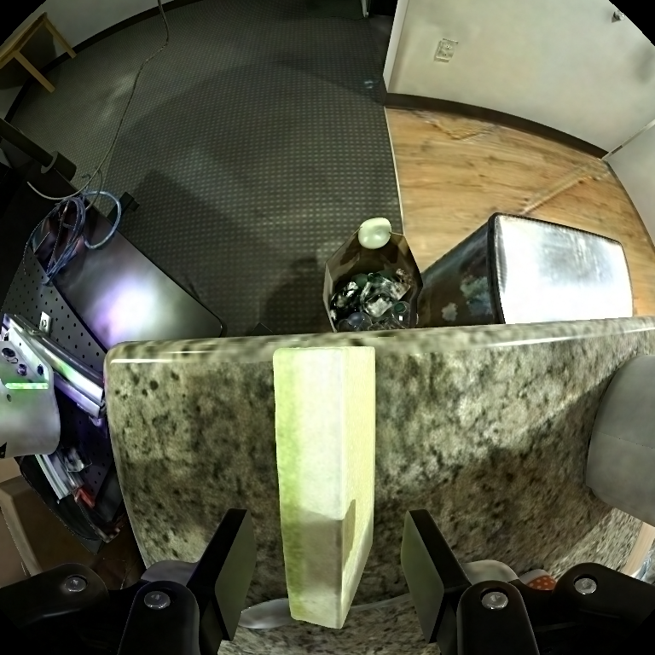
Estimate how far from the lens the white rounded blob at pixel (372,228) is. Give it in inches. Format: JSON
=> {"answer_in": 29.4}
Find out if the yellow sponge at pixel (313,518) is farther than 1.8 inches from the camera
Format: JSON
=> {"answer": true}
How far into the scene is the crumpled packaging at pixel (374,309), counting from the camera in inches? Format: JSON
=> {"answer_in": 30.6}
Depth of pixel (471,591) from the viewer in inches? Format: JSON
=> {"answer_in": 1.3}
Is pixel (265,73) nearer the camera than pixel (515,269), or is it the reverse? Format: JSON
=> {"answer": "pixel (515,269)"}
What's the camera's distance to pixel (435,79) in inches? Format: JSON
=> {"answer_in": 38.2}
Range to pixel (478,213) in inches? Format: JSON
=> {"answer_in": 45.5}
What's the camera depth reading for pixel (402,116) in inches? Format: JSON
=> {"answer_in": 46.7}
